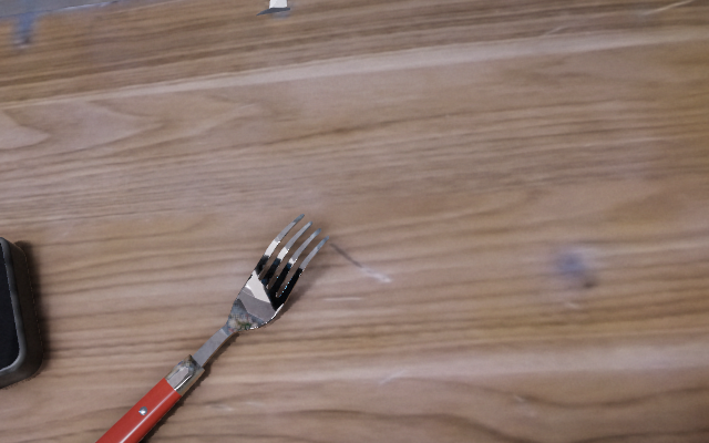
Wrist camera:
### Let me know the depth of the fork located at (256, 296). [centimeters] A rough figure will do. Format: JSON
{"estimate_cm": 39}

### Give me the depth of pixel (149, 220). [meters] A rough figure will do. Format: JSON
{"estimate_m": 0.42}

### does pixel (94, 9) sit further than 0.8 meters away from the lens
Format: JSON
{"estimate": false}

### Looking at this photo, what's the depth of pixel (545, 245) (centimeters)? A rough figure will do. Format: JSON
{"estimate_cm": 38}

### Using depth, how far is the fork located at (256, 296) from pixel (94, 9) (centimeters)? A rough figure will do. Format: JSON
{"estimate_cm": 23}

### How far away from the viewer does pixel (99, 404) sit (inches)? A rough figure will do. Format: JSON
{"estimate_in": 15}

